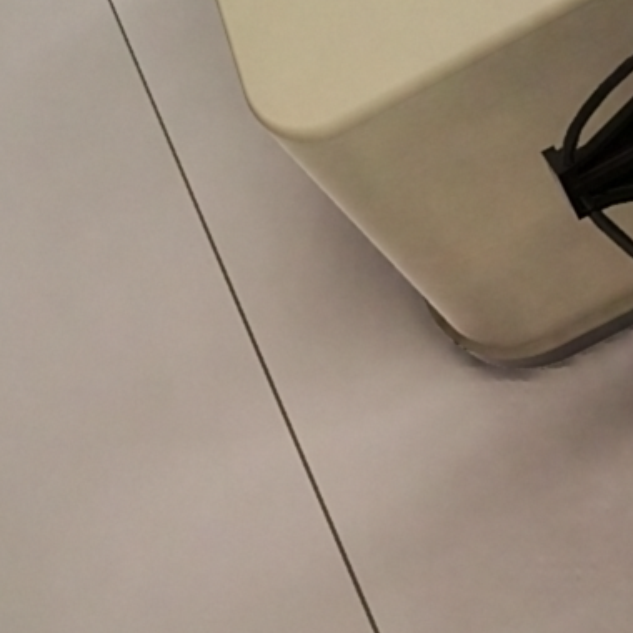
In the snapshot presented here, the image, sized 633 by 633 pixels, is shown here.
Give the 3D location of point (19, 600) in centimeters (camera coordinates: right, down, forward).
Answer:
(-13.5, 12.9, 134.6)

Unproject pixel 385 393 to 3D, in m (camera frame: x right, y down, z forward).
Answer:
(0.030, 0.034, 1.290)

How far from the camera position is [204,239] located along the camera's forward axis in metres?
1.367

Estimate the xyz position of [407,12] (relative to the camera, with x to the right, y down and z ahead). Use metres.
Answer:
(0.034, -0.113, 1.086)

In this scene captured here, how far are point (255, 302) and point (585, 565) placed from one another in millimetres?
218

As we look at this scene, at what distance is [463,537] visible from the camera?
124.6 centimetres

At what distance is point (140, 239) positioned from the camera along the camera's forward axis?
4.545ft

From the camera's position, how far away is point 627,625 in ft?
3.920

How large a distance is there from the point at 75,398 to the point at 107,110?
0.485 feet

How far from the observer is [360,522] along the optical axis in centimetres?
127.3

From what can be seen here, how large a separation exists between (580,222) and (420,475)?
0.155 m

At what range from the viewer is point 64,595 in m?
1.335

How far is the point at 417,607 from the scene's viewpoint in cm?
124.5

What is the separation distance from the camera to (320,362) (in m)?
1.312

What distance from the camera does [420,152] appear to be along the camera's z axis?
1.110m

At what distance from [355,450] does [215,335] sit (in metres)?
0.099
